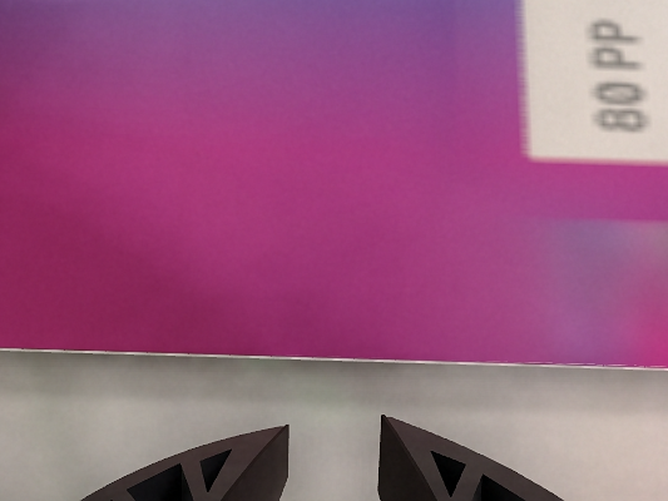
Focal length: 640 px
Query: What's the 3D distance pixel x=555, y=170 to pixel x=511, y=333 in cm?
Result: 4.1 centimeters
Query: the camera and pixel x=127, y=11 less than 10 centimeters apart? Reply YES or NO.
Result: NO
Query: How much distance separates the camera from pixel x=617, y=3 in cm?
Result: 16.5 centimeters
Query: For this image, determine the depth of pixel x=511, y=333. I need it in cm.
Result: 14.5 centimeters
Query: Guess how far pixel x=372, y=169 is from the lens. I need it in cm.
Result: 15.4 centimeters
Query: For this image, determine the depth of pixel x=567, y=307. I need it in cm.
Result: 14.6 centimeters
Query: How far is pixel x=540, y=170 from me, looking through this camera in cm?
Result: 15.4 centimeters
